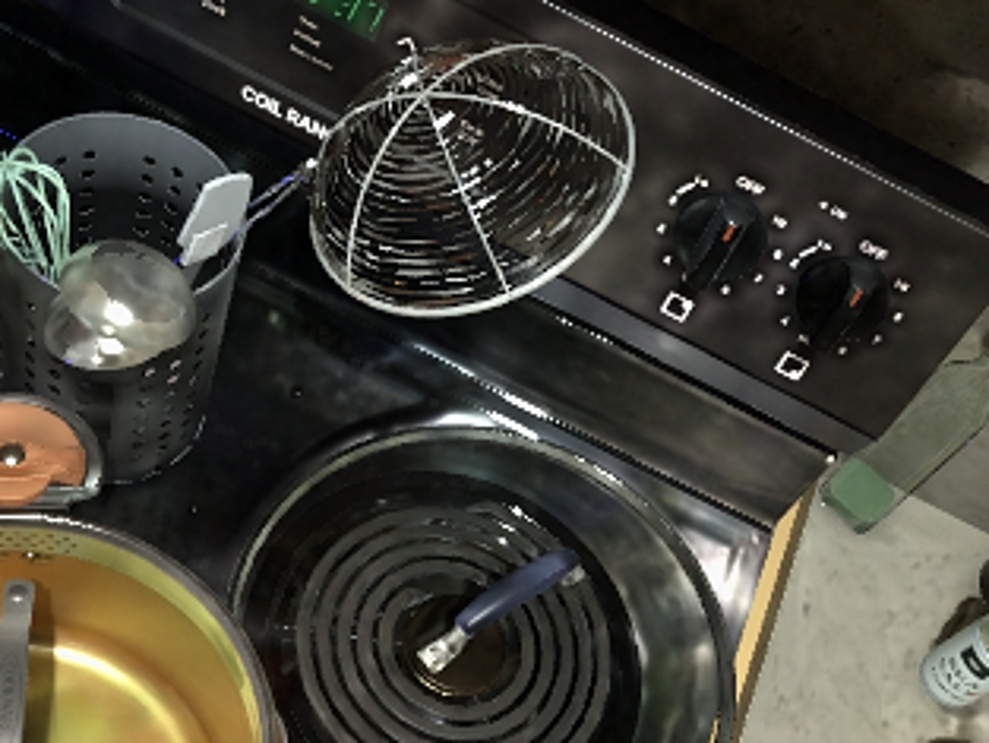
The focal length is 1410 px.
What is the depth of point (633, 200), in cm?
75.2
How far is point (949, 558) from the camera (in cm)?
103.4
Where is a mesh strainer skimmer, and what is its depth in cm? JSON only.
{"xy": [342, 128], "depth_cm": 63.2}
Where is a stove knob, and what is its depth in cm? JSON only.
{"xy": [857, 282], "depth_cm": 72.3}
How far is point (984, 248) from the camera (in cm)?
71.7
